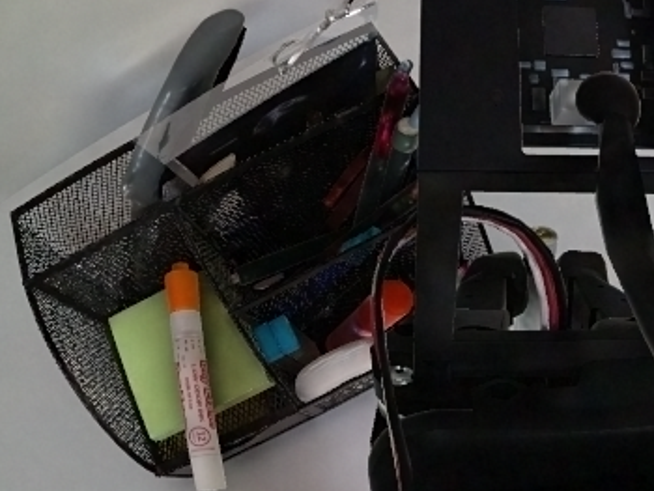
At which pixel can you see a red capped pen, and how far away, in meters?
(372, 183), 0.291 meters

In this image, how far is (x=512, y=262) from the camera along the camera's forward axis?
0.148 metres

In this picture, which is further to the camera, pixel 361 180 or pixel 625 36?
pixel 361 180

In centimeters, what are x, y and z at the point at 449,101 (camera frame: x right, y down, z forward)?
(1.5, -1.8, 7.1)

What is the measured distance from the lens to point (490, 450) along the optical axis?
0.069 meters

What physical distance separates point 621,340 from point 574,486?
2.2 centimetres

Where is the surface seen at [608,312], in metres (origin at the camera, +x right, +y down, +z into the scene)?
(0.060, 0.016, 0.119)

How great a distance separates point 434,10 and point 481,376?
51mm

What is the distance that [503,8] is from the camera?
0.071 m

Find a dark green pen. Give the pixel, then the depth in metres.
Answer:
(251, 275), 0.314 metres

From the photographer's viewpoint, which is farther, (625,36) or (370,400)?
(370,400)

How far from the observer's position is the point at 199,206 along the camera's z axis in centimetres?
28.9

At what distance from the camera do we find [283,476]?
34.3 cm

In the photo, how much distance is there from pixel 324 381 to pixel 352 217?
118 millimetres

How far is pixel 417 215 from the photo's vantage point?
2.96 inches

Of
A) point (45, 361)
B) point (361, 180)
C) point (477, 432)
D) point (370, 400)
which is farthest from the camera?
point (45, 361)

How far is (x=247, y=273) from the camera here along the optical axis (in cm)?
31.3

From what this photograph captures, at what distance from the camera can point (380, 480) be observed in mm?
74

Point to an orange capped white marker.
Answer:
(202, 417)

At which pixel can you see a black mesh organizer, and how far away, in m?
[49,292], 0.293 m

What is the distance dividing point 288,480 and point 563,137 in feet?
1.025
